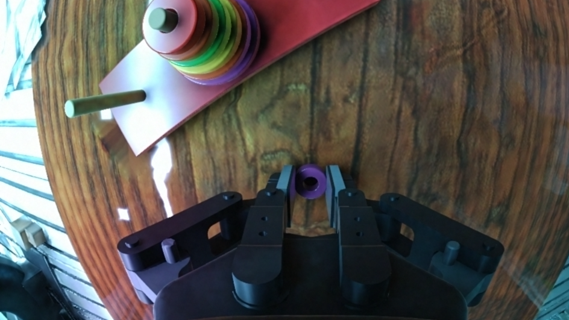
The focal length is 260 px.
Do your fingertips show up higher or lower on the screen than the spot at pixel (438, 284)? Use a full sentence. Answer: The fingertips are higher in the photo.
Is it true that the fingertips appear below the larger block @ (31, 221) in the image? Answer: No.
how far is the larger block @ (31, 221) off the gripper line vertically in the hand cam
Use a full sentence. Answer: Viewed through the wrist-mounted camera, the larger block @ (31, 221) is displaced vertically from the gripper's boresight by 9.1 cm down.
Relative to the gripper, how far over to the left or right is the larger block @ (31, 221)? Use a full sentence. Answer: The lateral shift required before the jaws line up with the larger block @ (31, 221) is 35.7 cm left.
